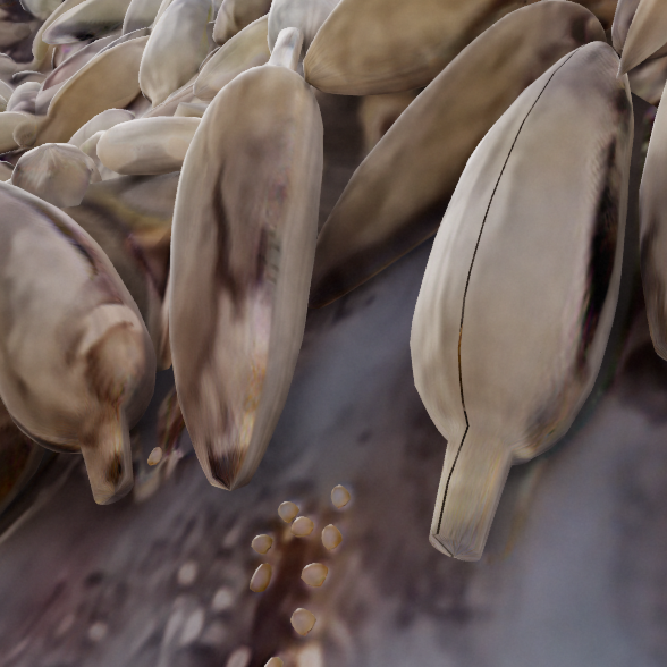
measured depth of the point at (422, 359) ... 22 centimetres.
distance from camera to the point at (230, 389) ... 28 centimetres.
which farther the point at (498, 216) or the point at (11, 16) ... The point at (11, 16).
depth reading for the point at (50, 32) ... 90 centimetres.
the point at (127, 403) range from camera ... 34 centimetres.
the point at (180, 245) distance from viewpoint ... 32 centimetres.
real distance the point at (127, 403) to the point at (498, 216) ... 20 centimetres.
